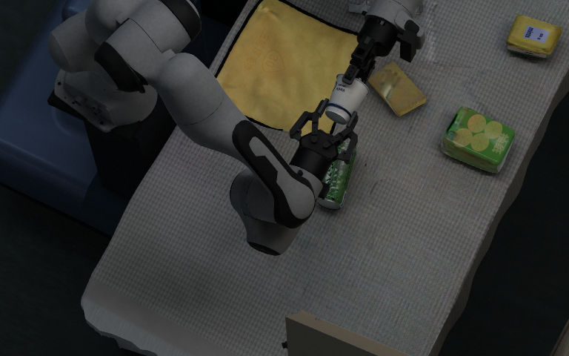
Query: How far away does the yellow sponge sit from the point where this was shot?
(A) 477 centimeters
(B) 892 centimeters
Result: A
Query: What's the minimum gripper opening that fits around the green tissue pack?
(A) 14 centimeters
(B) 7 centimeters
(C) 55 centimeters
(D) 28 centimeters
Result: A
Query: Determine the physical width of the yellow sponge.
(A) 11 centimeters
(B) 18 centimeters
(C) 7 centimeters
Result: C
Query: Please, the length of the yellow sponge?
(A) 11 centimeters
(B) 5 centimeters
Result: A
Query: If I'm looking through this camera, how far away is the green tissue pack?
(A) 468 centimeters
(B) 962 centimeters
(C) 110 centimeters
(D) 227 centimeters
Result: A
